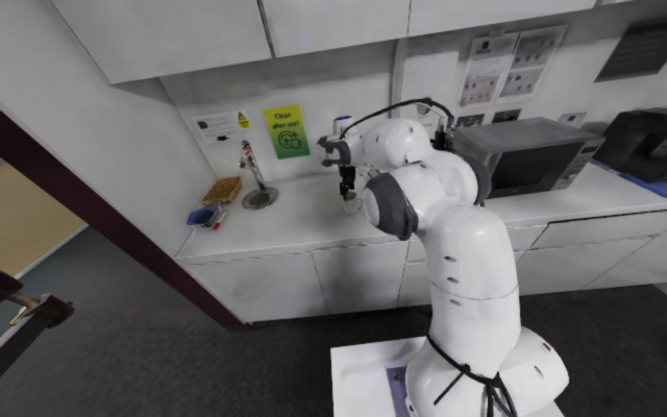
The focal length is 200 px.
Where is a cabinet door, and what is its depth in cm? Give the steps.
Position in the image: (372, 278)
Endpoints: (321, 282), (402, 273)
Apparent size = √((402 − 321)² + (282 − 273)²) = 81 px
Real size ≈ 44.4 cm
Distance = focal length × real size / apparent size = 200 × 44.4 / 81 = 109.6 cm
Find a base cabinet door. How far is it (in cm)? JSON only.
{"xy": [636, 267], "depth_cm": 113.0}
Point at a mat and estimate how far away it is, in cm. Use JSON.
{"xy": [655, 187], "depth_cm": 86.5}
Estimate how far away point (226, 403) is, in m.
1.173
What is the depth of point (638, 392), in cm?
101.4
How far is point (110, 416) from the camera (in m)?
1.193
